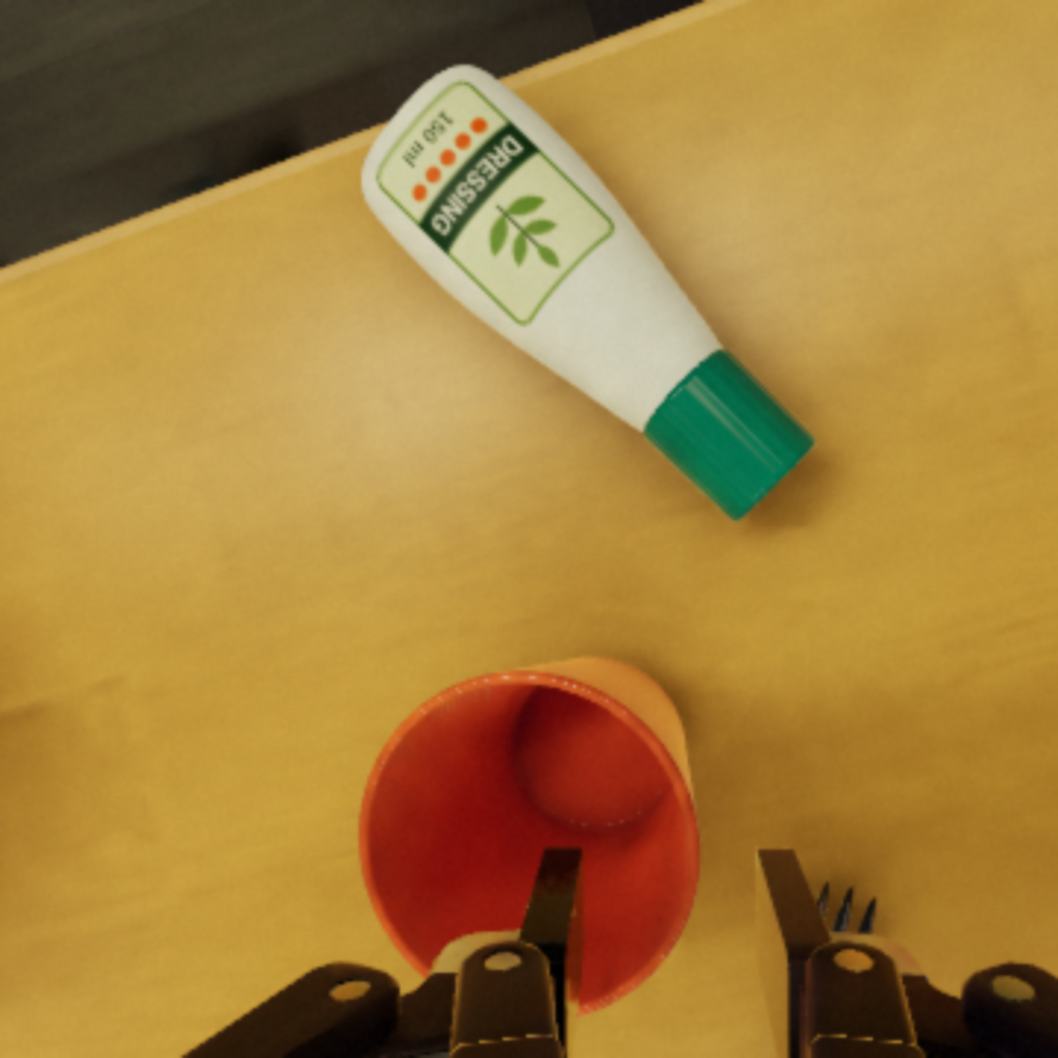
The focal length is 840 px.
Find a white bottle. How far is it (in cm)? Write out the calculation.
Location: (474, 198)
Opposite edges: (399, 110), (675, 386)
Apparent size = sqrt((675 - 399)^2 + (386 - 110)^2) = 390 px
Physical size ≈ 10.7 cm
Depth = focal length * physical size / apparent size = 840 * 10.7 / 390 = 23.0 cm
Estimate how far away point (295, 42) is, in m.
1.063
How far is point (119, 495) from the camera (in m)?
0.290
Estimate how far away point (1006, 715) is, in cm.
25.3
